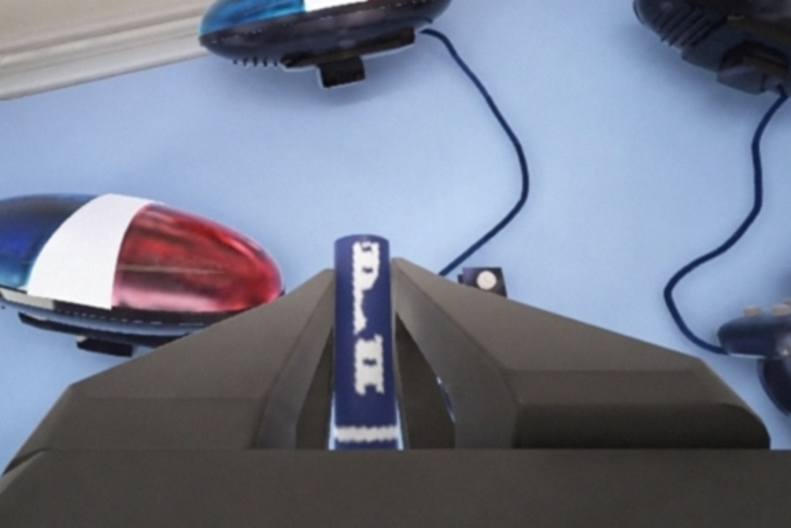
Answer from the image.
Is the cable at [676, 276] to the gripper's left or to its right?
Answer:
Right.
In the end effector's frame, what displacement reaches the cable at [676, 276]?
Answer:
Right: 12.8 cm, down: 3.7 cm, forward: 6.7 cm.
